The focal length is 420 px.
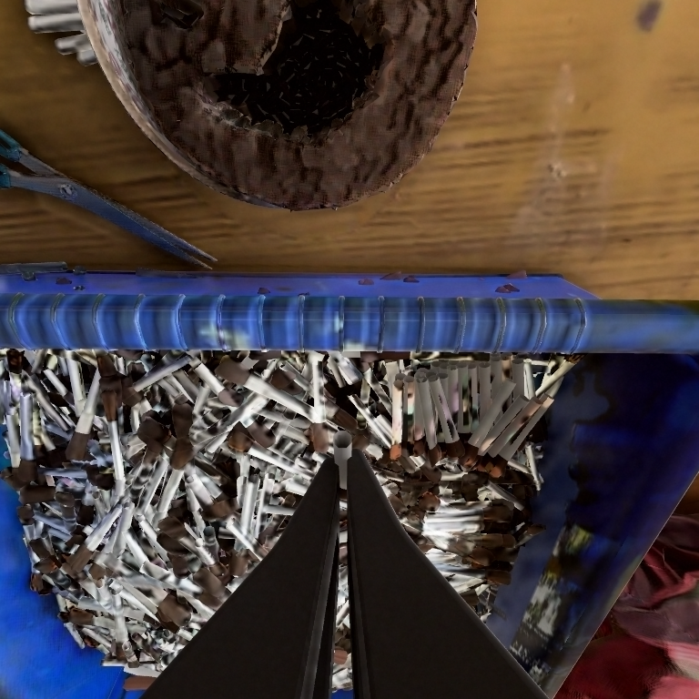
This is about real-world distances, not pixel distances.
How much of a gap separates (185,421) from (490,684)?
0.405 feet

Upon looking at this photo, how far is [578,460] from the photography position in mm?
146

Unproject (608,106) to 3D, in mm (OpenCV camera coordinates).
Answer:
(80, -75, 129)

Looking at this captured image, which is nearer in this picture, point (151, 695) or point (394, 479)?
point (151, 695)

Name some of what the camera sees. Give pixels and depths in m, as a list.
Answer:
- small brown-tipped stick [504, 422]: 0.142 m

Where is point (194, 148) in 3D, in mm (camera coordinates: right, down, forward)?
(-38, -49, 101)

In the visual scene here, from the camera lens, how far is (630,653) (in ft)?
0.686

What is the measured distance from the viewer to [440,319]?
0.286 ft

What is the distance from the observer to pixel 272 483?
14.1cm

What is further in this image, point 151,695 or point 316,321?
point 316,321

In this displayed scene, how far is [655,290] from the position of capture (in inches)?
6.36

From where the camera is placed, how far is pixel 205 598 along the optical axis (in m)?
0.150

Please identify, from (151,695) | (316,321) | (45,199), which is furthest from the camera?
(45,199)

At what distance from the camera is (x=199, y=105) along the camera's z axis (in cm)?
9.7

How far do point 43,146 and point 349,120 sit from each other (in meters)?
0.105

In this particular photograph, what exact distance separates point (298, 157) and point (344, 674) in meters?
0.216

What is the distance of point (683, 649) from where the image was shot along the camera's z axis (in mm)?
181

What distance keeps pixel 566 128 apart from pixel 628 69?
0.83 inches
